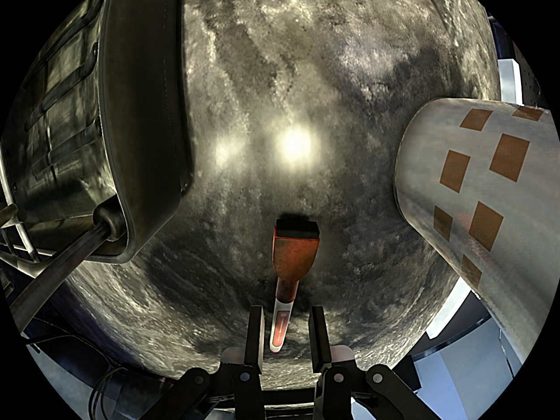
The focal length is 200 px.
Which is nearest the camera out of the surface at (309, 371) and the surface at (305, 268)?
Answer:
the surface at (305, 268)
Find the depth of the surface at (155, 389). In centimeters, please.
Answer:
19.2 cm
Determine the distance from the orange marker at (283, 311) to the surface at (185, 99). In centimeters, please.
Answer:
11.3 cm
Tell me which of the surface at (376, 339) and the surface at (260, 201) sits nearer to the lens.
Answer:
the surface at (260, 201)
